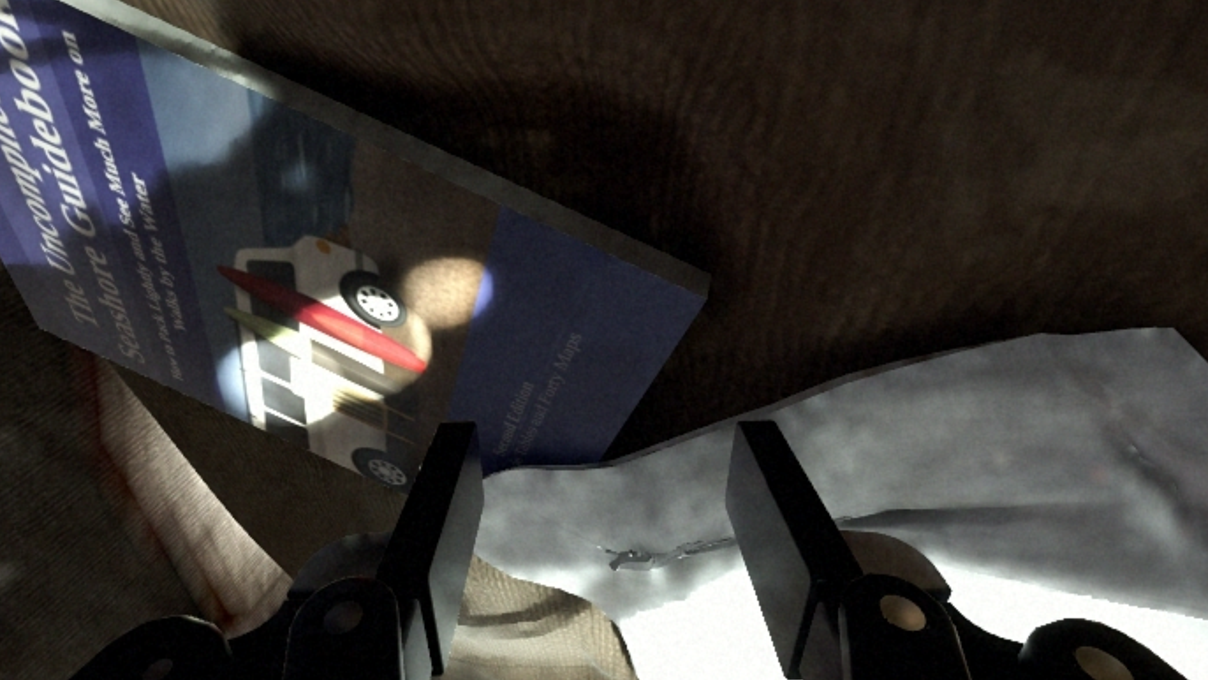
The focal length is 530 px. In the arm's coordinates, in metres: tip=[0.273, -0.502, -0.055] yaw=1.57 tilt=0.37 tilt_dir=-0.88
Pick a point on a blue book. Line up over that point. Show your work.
Blue book: at (113, 214)
Spot straight below the gripper: (639, 345)
Offset right in the image ≈ -0.164 m
Offset up in the image ≈ 0.014 m
Image right, in the arm's axes = (cos(yaw), sin(yaw)) = (cos(1.57), sin(1.57)) = (0.001, 1.000)
Image up, in the arm's axes = (-sin(yaw), cos(yaw)) = (-1.000, 0.001)
Move = offset right × image right + offset up × image up = -0.164 × (0.001, 1.000) + 0.014 × (-1.000, 0.001) = (-0.014, -0.164) m
Target = tip + move = (0.273, -0.502) + (-0.014, -0.164) = (0.259, -0.666) m
Distance to move = √((-0.014)² + (-0.164)²) = 0.165 m
Already lined up (within 0.02 m)? 0.165 ≥ 0.02, so no
